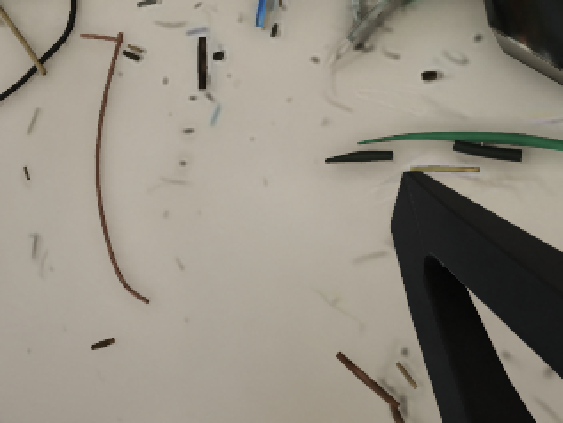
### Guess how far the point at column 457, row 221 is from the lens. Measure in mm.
101 mm

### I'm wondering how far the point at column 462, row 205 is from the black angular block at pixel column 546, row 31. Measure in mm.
133 mm

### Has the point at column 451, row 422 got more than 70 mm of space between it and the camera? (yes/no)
yes

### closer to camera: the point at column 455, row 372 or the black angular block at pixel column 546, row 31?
the point at column 455, row 372

